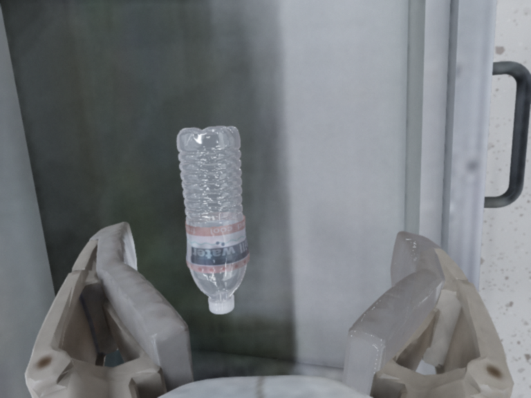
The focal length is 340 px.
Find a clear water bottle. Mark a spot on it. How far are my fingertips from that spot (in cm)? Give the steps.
Where the fingertips would meet: pixel (264, 245), depth ≈ 16.4 cm
Clear water bottle: pixel (211, 195), depth ≈ 32.6 cm
Forward = object depth − fingertip depth = 32.6 − 16.4 = 16.2 cm
Right of the fingertips ≈ -5.2 cm
Down from the fingertips ≈ -2.5 cm
Total distance = √(forward² + right² + down²) = √(16.2² + (-5.2)² + (-2.5)²) = 17.2 cm
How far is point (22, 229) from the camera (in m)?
0.172
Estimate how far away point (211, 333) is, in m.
0.432
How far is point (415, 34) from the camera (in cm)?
25.9
